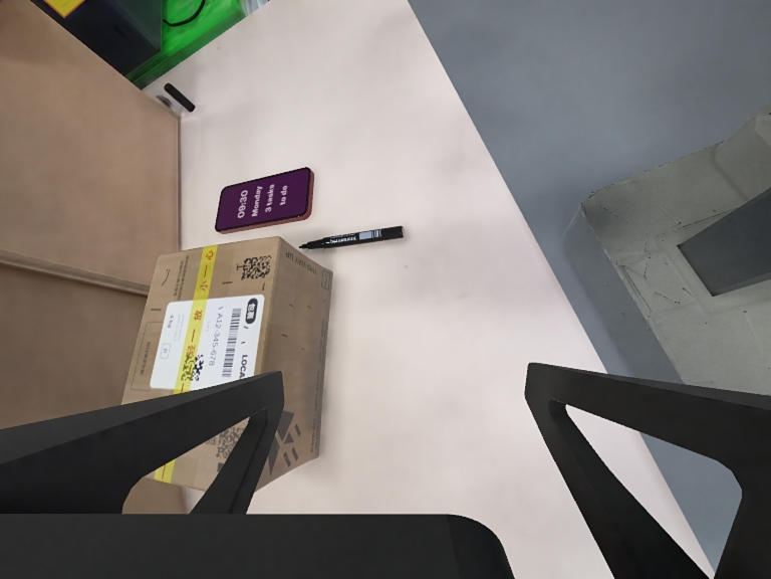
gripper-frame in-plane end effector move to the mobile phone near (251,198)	19.6 centimetres left / 9.0 centimetres up
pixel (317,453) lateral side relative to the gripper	left
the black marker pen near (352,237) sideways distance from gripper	4.4 centimetres left
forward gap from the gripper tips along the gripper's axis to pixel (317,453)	14.6 centimetres
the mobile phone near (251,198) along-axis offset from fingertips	32.9 centimetres
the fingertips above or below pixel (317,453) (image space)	above
